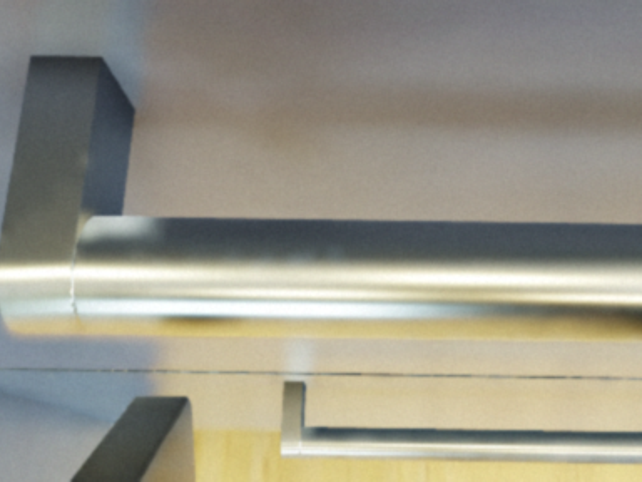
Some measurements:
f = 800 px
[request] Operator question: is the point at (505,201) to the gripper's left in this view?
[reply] no
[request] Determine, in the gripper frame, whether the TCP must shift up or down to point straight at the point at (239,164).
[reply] up
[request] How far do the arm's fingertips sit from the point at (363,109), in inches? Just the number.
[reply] 2.0
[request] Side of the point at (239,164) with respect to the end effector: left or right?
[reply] left
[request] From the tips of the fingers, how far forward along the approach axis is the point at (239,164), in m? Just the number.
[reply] 0.039
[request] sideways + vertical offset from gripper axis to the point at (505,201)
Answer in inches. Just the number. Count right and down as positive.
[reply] 0.7, -1.0
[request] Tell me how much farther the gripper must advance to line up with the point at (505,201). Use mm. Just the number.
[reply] 53
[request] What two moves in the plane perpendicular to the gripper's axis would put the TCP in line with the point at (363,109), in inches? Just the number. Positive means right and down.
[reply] -0.4, -1.8
